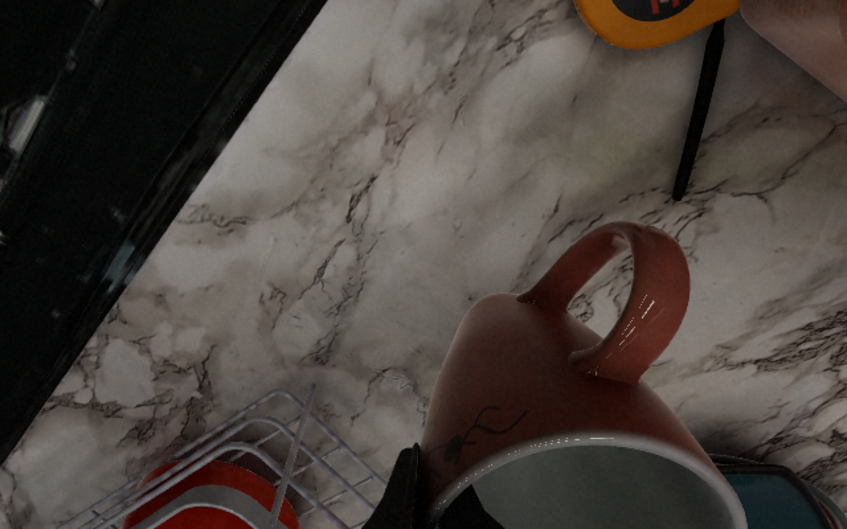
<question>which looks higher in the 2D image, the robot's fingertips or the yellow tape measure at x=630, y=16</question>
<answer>The yellow tape measure at x=630, y=16</answer>
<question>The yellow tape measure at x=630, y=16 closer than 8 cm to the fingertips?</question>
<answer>Nope</answer>
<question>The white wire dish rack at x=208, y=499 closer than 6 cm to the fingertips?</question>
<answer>Nope</answer>
